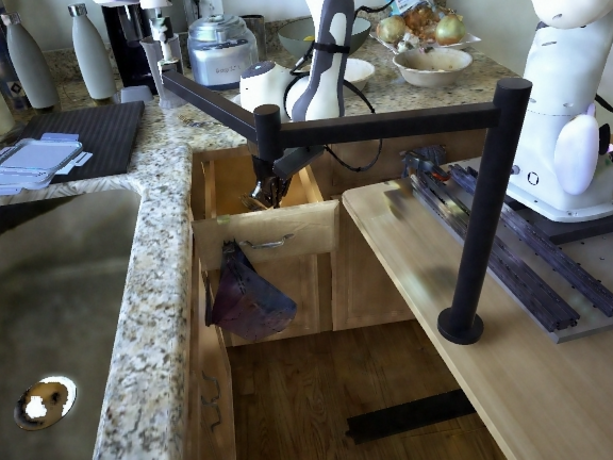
- the spot at pixel (23, 377) camera depth: 34.0 inches
- the cloth at (236, 304) camera depth: 40.8 inches
- the light blue container lid at (66, 147) camera depth: 41.7 inches
- the spot at pixel (341, 368) camera depth: 65.0 inches
- the spot at pixel (418, 145) camera depth: 48.9 inches
